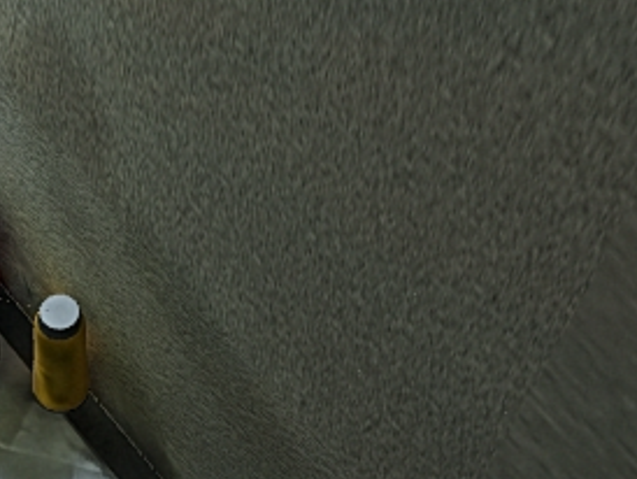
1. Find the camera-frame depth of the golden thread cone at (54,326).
1.18 meters
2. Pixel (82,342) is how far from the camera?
1.21 meters
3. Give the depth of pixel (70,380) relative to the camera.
1.24 meters
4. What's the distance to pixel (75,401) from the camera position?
1.27 meters
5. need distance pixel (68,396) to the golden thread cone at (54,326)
0.10 meters
